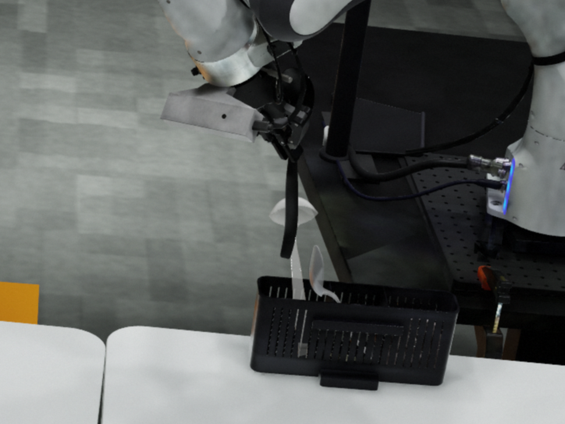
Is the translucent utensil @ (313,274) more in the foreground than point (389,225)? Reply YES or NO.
YES
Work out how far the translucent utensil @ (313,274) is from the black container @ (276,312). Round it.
~8 centimeters
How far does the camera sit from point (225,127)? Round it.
~250 centimeters
